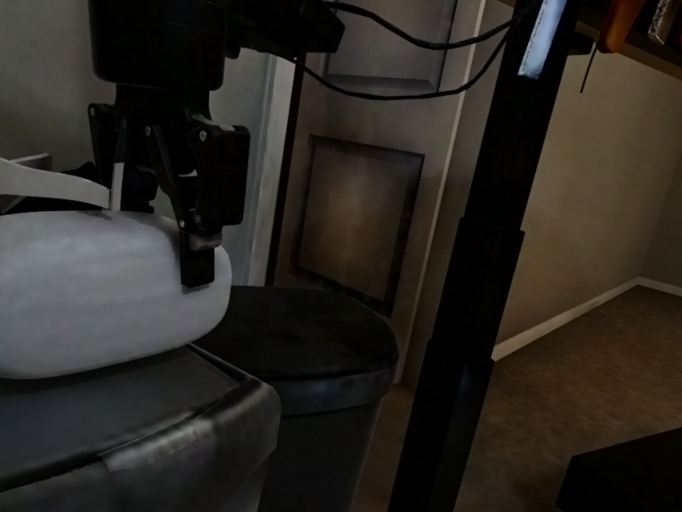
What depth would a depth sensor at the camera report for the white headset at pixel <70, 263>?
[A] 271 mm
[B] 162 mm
A
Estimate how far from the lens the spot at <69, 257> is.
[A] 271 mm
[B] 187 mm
A
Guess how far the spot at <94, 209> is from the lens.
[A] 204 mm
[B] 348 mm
B
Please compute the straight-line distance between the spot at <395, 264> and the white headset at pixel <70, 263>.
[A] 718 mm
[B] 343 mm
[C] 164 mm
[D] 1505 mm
D
